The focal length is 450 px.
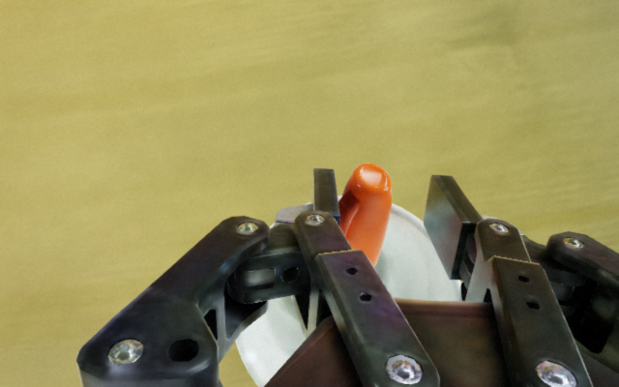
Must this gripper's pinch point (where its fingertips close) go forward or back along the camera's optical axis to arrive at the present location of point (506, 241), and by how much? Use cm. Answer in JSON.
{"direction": "back", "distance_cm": 5.3}

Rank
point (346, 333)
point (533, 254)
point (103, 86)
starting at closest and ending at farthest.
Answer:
point (346, 333) < point (533, 254) < point (103, 86)

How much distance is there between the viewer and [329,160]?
10.69 inches

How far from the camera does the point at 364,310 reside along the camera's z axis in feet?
0.282

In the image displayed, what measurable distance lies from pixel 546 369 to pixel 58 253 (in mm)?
268

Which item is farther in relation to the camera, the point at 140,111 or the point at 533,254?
the point at 140,111

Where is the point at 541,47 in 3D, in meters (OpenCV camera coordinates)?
(0.143, -0.090, 0.276)

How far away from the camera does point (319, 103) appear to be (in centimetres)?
27.1

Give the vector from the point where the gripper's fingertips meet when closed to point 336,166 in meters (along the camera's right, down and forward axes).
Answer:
(-0.011, -0.017, 0.099)

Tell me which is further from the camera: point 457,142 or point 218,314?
point 457,142

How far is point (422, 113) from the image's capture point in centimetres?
27.4

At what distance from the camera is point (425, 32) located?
0.896 ft

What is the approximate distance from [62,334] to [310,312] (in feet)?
0.726

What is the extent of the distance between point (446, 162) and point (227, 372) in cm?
18.5

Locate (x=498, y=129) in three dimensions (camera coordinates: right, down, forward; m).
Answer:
(0.116, -0.040, 0.276)

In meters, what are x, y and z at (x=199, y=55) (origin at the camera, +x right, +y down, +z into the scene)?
(-0.066, -0.082, 0.268)

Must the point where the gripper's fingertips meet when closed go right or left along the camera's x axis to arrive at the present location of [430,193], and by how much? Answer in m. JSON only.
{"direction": "right", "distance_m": 0.019}

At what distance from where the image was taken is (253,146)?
0.885 ft

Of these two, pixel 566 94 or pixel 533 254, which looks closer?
pixel 533 254

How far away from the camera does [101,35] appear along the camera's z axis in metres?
0.265

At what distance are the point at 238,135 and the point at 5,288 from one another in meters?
0.164

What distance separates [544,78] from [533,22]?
35 mm

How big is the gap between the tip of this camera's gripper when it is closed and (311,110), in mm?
113

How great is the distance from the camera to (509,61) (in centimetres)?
27.5

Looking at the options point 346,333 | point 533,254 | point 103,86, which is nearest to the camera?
point 346,333

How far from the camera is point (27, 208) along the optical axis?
0.265 meters

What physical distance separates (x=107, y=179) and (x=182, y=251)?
6.1cm
